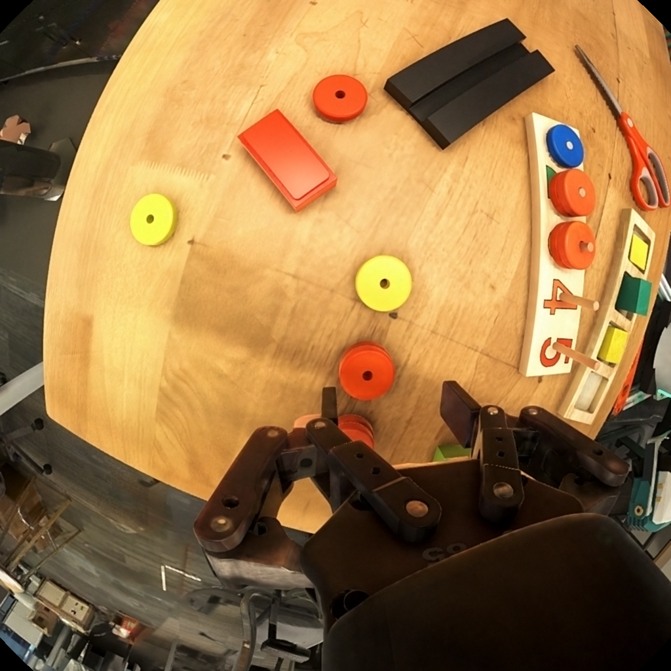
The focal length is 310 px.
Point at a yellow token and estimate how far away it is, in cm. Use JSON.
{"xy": [373, 275], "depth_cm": 19.6}
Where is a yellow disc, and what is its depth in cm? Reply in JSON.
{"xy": [149, 230], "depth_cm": 18.2}
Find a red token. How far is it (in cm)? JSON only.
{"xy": [354, 107], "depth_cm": 16.7}
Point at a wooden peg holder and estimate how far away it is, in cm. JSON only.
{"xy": [544, 350], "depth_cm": 21.2}
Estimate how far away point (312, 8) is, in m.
0.148
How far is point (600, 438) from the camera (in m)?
0.422
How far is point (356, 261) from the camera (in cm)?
20.4
